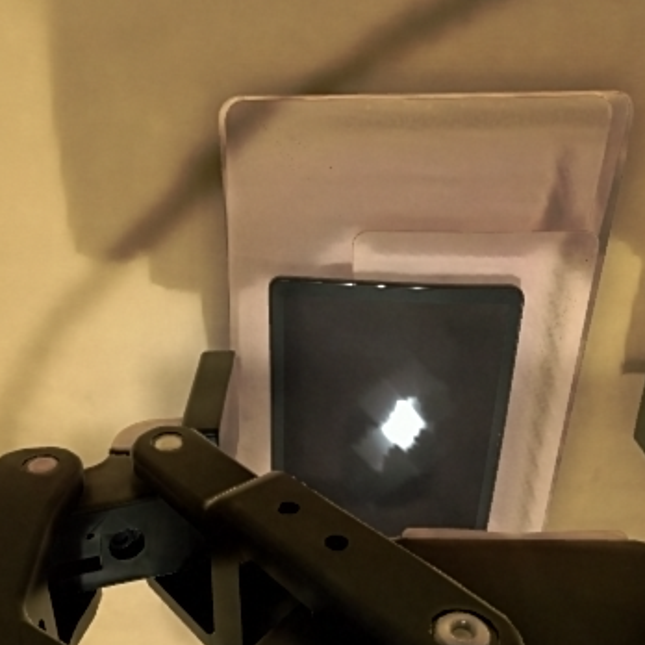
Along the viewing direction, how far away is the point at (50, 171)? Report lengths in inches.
Roughly 6.1 inches.
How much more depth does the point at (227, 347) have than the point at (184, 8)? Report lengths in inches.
Roughly 1.0 inches.
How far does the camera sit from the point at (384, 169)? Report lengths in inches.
Roughly 5.8 inches.
